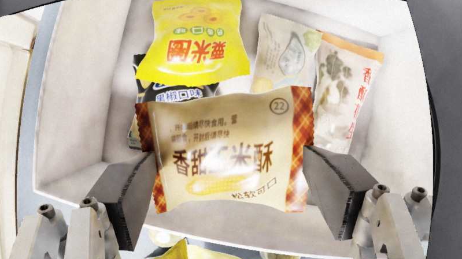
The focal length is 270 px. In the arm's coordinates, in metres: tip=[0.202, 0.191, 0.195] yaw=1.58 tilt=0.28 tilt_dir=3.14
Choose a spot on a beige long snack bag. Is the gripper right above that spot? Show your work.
Beige long snack bag: pixel (280, 64)
Spot straight below the gripper: (221, 133)
Gap right in the image ≈ 0.056 m
Gap up in the image ≈ 0.060 m
Image right, in the arm's axes = (cos(yaw), sin(yaw)) = (cos(1.58), sin(1.58)) = (-0.009, 1.000)
Image up, in the arm's axes = (-sin(yaw), cos(yaw)) = (-1.000, -0.009)
Move = gap right × image right + gap up × image up = 0.056 × (-0.009, 1.000) + 0.060 × (-1.000, -0.009) = (-0.061, 0.055) m
Goal = tip + move = (0.202, 0.191) + (-0.061, 0.055) = (0.141, 0.246) m
Length of the move = √((-0.061)² + 0.055²) = 0.082 m
Lined up (within 0.02 m)? 0.082 ≥ 0.02, so no
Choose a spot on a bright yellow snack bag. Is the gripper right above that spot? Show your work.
Bright yellow snack bag: pixel (189, 24)
Spot straight below the gripper: (221, 133)
Gap right in the image ≈ -0.024 m
Gap up in the image ≈ 0.098 m
Image right, in the arm's axes = (cos(yaw), sin(yaw)) = (cos(1.58), sin(1.58)) = (-0.009, 1.000)
Image up, in the arm's axes = (-sin(yaw), cos(yaw)) = (-1.000, -0.009)
Move = gap right × image right + gap up × image up = -0.024 × (-0.009, 1.000) + 0.098 × (-1.000, -0.009) = (-0.098, -0.025) m
Goal = tip + move = (0.202, 0.191) + (-0.098, -0.025) = (0.104, 0.166) m
Length of the move = √((-0.098)² + (-0.025)²) = 0.101 m
Lined up (within 0.02 m)? 0.101 ≥ 0.02, so no
